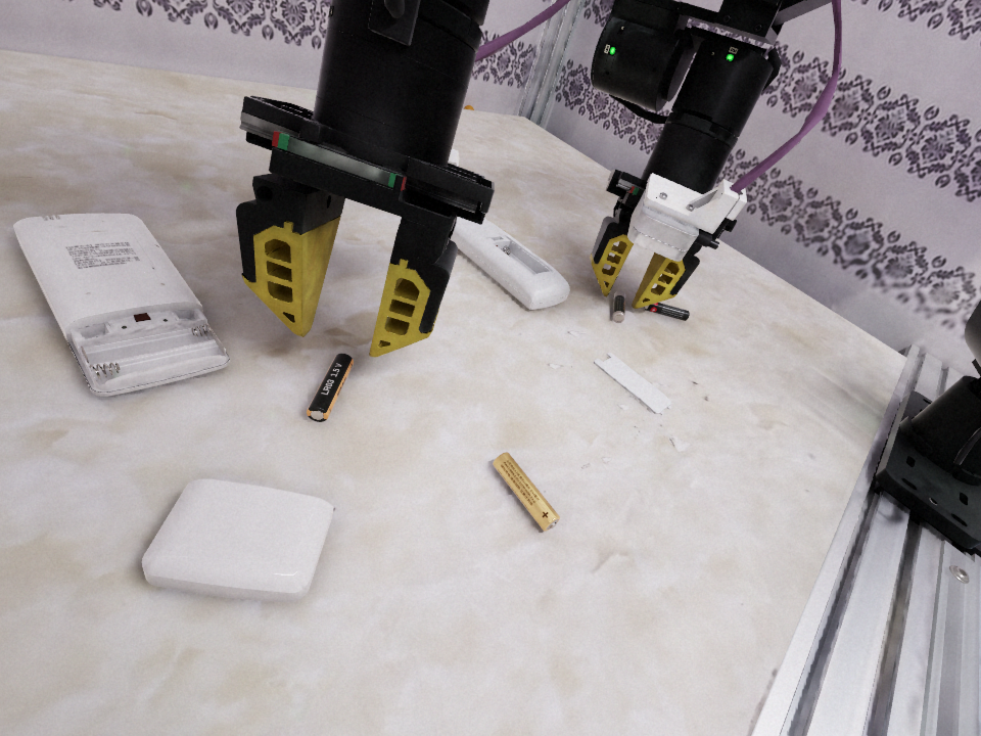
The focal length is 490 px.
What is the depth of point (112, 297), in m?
0.227
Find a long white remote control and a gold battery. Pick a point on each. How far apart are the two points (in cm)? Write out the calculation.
Long white remote control: pixel (489, 245), depth ≈ 39.6 cm
Gold battery: pixel (524, 491), depth ≈ 23.7 cm
Gap in the image plane ≈ 16.2 cm
Depth gap = 39.6 − 23.7 = 15.9 cm
Distance = √(gap in the image plane² + depth gap²) = √(16.2² + 15.9²) = 22.7 cm
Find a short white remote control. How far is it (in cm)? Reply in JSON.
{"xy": [115, 352], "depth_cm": 22.1}
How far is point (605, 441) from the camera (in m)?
0.298
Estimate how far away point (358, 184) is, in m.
0.186
